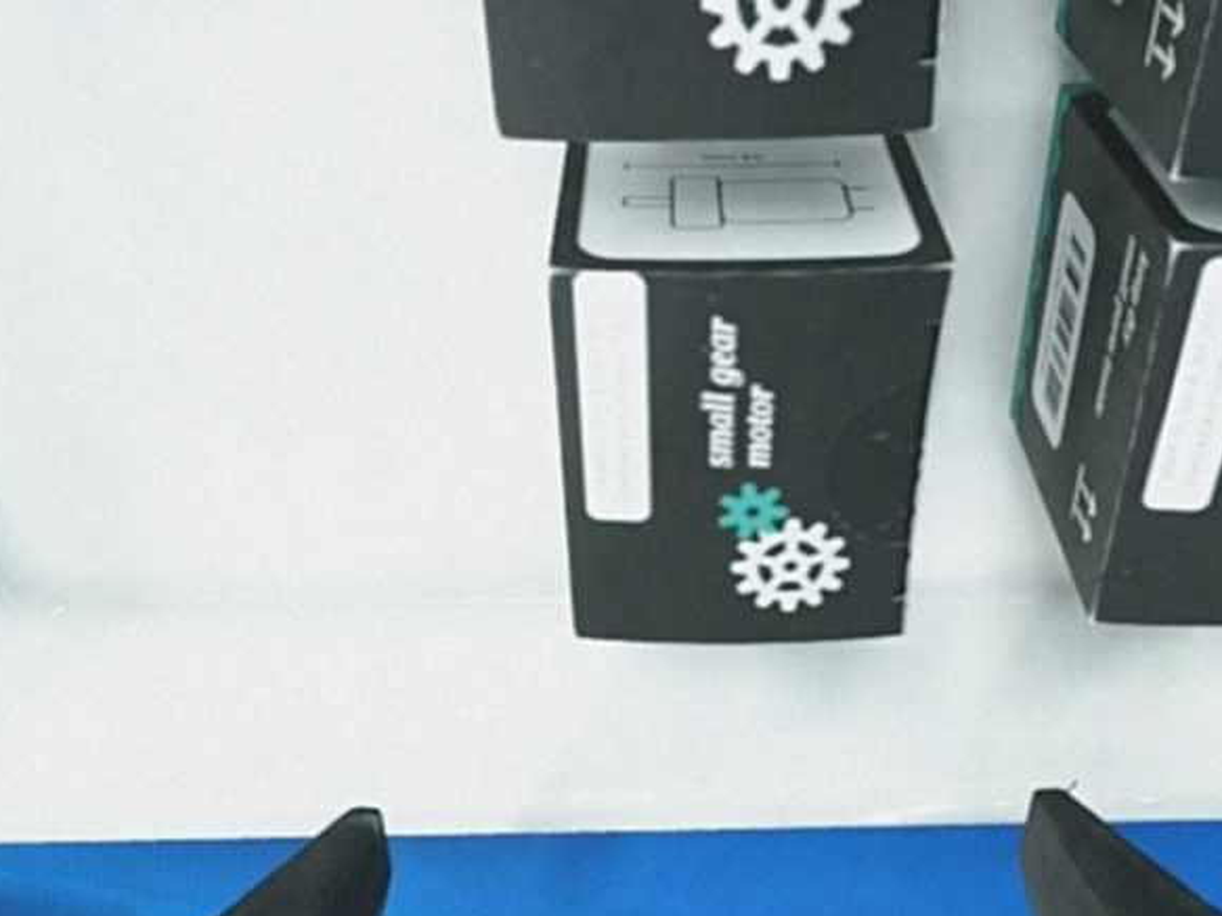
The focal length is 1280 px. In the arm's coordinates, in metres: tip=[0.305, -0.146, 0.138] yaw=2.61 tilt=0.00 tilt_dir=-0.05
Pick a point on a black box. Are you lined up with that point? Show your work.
Black box: at (671, 321)
Going straight down, the gripper lands at: (697, 548)
Error right in the image ≈ -0.004 m
Error up in the image ≈ 0.034 m
Image right, in the arm's axes = (cos(yaw), sin(yaw)) = (cos(2.61), sin(2.61)) = (-0.862, 0.507)
Image up, in the arm's axes = (-sin(yaw), cos(yaw)) = (-0.507, -0.862)
Move = error right × image right + error up × image up = -0.004 × (-0.862, 0.507) + 0.034 × (-0.507, -0.862) = (-0.014, -0.031) m
Target = tip + move = (0.305, -0.146) + (-0.014, -0.031) = (0.291, -0.177) m
Length of the move = √((-0.014)² + (-0.031)²) = 0.034 m
Lined up (within 0.02 m)? 0.034 ≥ 0.02, so no
